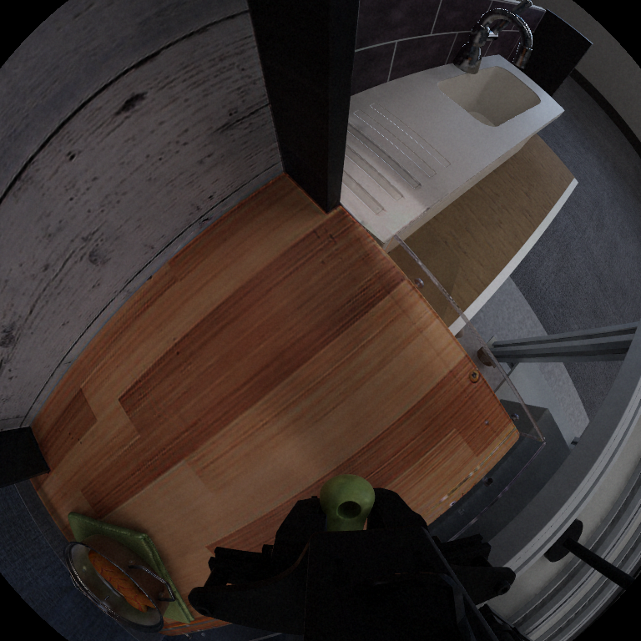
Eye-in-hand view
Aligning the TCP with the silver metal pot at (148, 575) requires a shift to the left.
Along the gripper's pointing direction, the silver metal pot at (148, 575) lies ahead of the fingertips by 19 millimeters.
